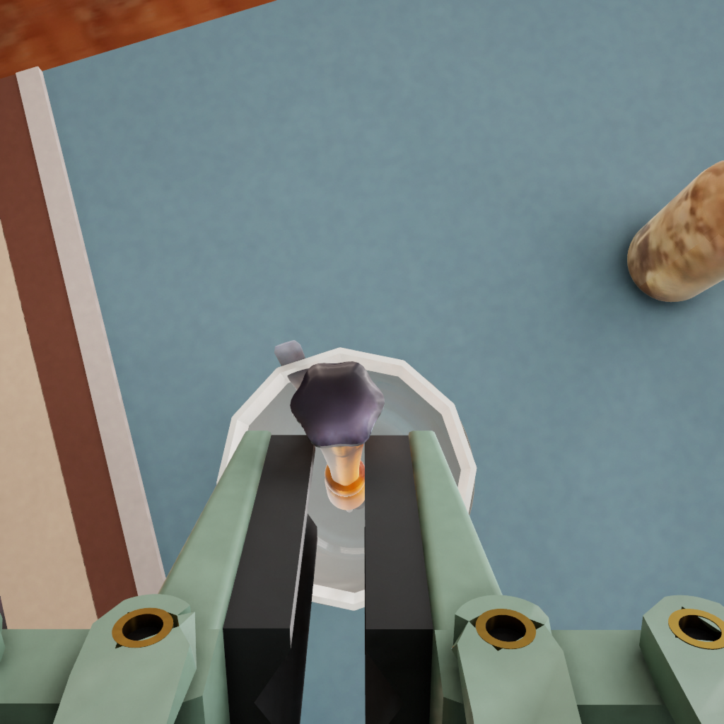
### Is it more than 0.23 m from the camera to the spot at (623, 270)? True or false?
True.

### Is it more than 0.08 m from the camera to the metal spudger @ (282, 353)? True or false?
True.

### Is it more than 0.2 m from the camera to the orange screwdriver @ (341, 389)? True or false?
False.

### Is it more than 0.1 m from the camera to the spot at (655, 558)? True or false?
True.

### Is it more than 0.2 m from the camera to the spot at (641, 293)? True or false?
True.

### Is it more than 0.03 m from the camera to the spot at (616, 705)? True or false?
True.

